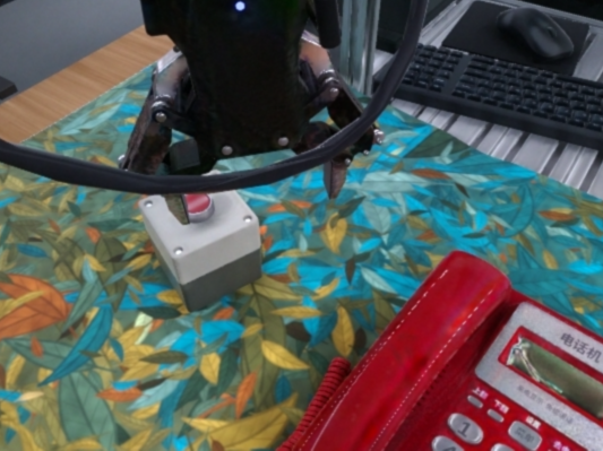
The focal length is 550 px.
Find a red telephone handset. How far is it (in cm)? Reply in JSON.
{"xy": [453, 280], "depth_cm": 38.3}
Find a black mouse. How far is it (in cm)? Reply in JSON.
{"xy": [535, 41], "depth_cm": 72.2}
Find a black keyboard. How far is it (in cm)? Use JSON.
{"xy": [463, 77], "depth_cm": 67.5}
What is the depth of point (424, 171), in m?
0.590
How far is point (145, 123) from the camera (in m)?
0.311
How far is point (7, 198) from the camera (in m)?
0.577
